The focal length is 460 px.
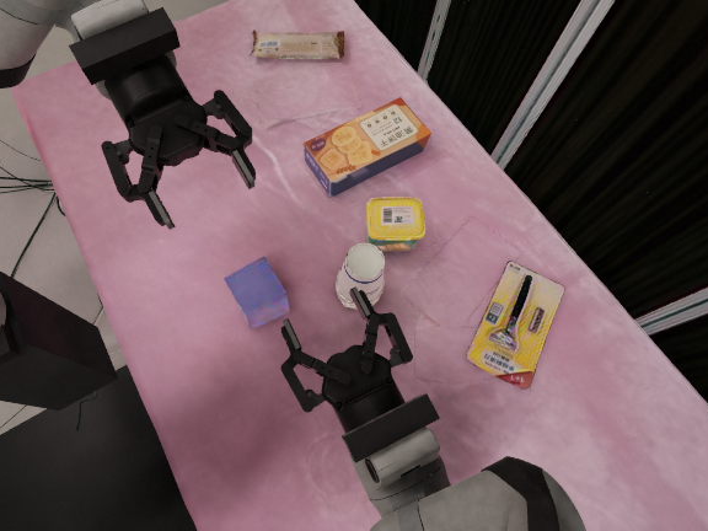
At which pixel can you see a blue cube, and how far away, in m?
(272, 298), 0.641 m

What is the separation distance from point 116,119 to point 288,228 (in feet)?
1.339

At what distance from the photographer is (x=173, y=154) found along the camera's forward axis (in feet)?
1.470

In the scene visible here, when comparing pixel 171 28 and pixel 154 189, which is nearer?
pixel 171 28

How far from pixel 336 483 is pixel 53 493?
88.6cm

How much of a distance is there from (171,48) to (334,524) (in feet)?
1.967

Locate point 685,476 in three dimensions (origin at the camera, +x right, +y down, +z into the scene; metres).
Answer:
(0.448, 0.287, 0.667)

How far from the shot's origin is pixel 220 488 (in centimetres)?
61.1

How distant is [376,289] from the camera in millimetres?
677

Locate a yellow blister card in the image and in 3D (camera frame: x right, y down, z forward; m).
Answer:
(523, 316), at (0.259, 0.079, 0.736)

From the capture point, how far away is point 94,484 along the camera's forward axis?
1.084 meters

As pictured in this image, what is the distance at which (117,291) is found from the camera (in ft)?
2.316

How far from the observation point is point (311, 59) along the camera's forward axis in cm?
92.0

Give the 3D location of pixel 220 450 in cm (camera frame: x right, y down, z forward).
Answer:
(-18.9, 26.1, 63.0)

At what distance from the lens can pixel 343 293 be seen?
2.288 ft

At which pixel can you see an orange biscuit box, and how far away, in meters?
(350, 160), 0.768 meters

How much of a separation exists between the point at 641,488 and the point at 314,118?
2.527 feet

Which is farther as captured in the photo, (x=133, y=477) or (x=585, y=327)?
(x=133, y=477)

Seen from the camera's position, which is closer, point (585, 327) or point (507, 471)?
point (507, 471)

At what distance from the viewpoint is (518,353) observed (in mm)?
713
